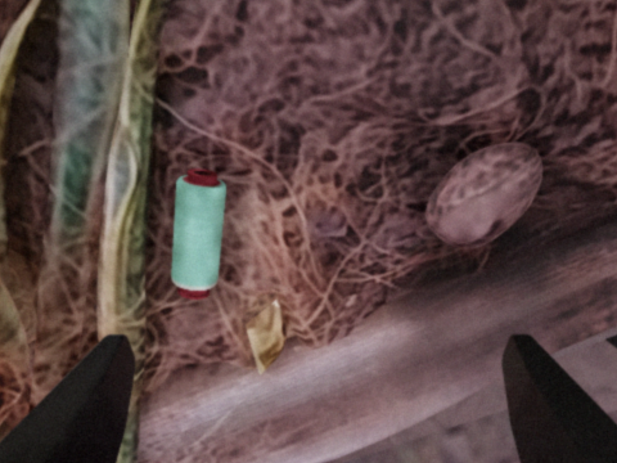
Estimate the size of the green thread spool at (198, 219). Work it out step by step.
Actual size ≈ 5.5 cm
Opposite edges: (193, 299), (202, 169)
Size in the image = √((202 - 193)² + (299 - 169)²) = 130 px
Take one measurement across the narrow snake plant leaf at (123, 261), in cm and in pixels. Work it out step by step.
Actual size ≈ 2.1 cm
Opposite edges: (97, 260), (144, 263)
Size in the image = √((144 - 97)² + (263 - 260)²) = 47 px
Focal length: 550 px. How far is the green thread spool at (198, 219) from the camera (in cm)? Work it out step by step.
Distance from the camera = focal length · actual size / size in the image = 550 · 5.5 / 130 = 23.3 cm
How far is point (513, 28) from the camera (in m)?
0.18
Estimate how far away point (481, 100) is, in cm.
18.4
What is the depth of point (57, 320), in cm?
24.3
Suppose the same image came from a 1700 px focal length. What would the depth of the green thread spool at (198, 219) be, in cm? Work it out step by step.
Distance from the camera = focal length · actual size / size in the image = 1700 · 5.5 / 130 = 71.9 cm
